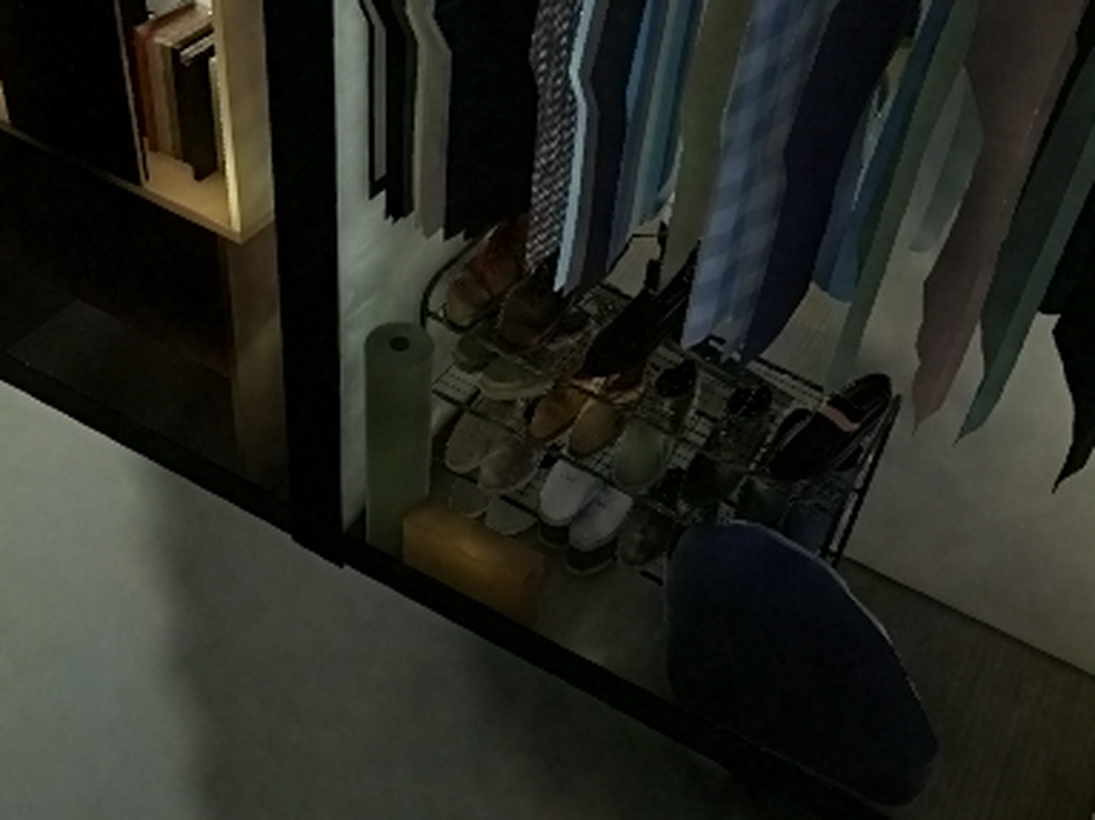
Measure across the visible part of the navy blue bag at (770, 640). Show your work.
Physical size ≈ 50.8 cm
Opposite edges: (663, 587), (926, 718)
Size in pixels = √((926 - 663)² + (718 - 587)²) = 294 px
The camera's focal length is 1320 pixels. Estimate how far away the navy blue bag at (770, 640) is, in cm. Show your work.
Depth = focal length · physical size / size in pixels = 1320 · 50.8 / 294 = 228.1 cm
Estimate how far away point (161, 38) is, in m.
2.346
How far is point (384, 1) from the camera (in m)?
1.907
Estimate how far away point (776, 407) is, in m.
3.167
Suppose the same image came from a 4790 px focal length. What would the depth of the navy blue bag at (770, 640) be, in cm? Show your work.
Depth = focal length · physical size / size in pixels = 4790 · 50.8 / 294 = 827.7 cm
